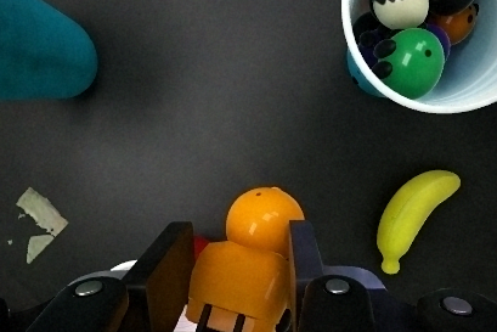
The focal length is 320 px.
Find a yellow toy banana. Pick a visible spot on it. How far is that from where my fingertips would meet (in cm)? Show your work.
Where the fingertips would meet: pixel (242, 247), depth: about 10.5 cm
Yellow toy banana: pixel (395, 215), depth: about 24.4 cm
Forward = object depth - fingertip depth = 24.4 - 10.5 = 13.9 cm
Right of the fingertips: about 10.3 cm
Down from the fingertips: about 0.1 cm
Distance = sqrt(forward^2 + right^2 + down^2) = sqrt(13.9^2 + 10.3^2 + 0.1^2) = 17.3 cm
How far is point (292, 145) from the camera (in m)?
0.27
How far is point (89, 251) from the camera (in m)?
0.30
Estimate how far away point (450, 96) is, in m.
0.17
